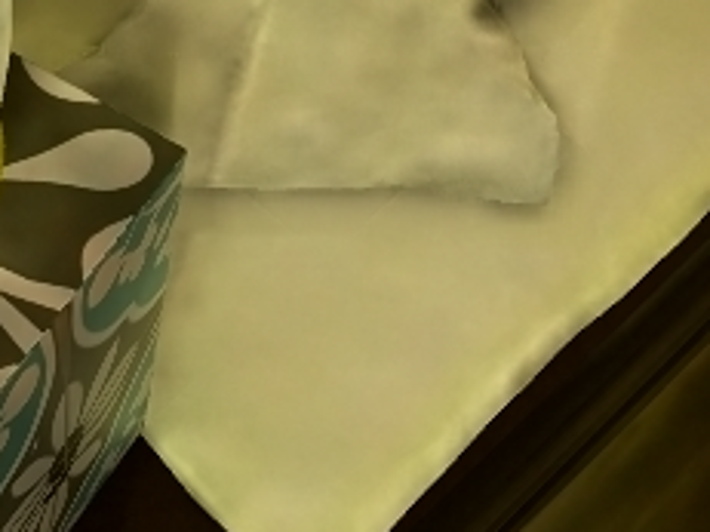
Range to the crumpled white cloth at (170, 1) in metres? Roughly is fine. 0.71 metres
Of pixel (145, 299) and pixel (336, 173), which one is farther from the camera? pixel (336, 173)
Given 0.3 metres, is pixel (19, 512) nearer the camera than that? no
Tell me the distance between the camera and pixel (607, 133). In metres, please. Roughly is fine. 0.74 metres
Report the depth value at pixel (336, 330). In metres, please. Roughly is fine. 0.70 metres
How far away does pixel (35, 382) sit from the point where this was shot in metres? Roughly is fine. 0.54 metres
